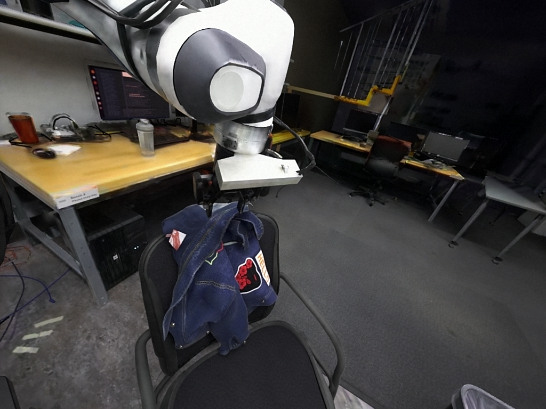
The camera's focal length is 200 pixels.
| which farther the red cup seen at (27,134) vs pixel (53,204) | The red cup seen at (27,134) |
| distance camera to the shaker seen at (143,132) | 1.35 meters |
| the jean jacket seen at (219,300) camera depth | 0.55 meters |
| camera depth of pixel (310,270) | 1.82 meters |
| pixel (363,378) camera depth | 1.18 meters |
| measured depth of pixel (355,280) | 1.81 meters |
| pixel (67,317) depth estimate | 1.16 meters |
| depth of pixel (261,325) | 0.86 meters |
